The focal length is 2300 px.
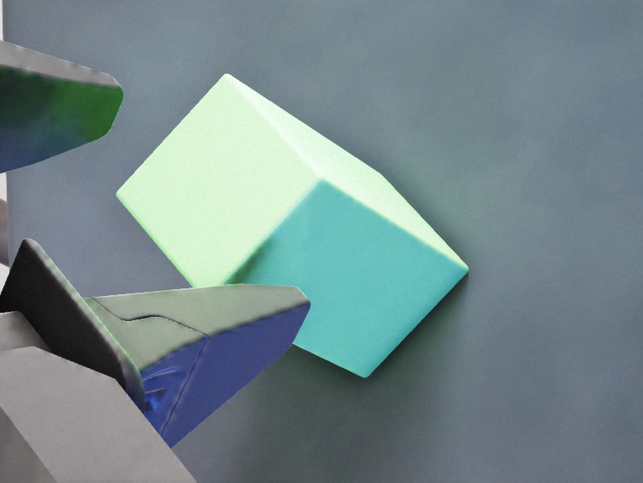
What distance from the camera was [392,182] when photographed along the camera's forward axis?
1.431 feet

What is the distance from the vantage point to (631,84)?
16.46 inches

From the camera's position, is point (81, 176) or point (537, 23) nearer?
point (537, 23)

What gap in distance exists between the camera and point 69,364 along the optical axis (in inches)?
11.31

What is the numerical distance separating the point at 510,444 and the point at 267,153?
2.90 inches

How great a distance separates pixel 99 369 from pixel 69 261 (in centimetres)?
17.1

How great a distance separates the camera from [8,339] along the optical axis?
0.993 feet

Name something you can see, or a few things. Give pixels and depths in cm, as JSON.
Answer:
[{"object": "green block", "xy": [234, 161], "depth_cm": 38.1}]

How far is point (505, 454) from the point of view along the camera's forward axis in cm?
41.0

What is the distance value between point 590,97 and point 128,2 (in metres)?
0.108

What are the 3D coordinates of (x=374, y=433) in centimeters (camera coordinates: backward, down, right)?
(-42.4, 3.5, 1.0)

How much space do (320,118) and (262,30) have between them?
25 millimetres

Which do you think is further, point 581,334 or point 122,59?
point 122,59

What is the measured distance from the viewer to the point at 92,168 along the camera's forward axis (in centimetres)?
47.0

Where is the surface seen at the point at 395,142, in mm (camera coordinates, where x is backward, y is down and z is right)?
(-438, -19, 14)

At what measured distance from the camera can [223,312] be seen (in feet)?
1.139

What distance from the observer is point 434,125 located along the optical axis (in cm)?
43.5

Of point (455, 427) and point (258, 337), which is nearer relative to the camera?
point (258, 337)
